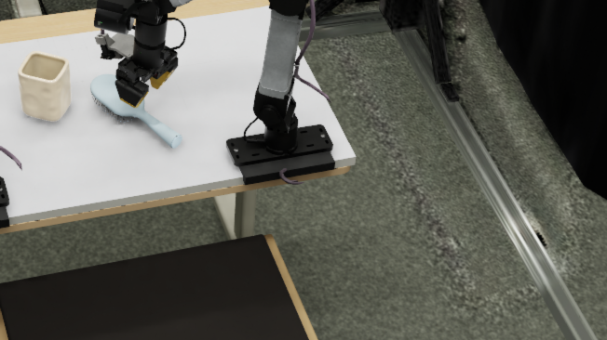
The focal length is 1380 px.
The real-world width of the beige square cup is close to 0.10 meters.
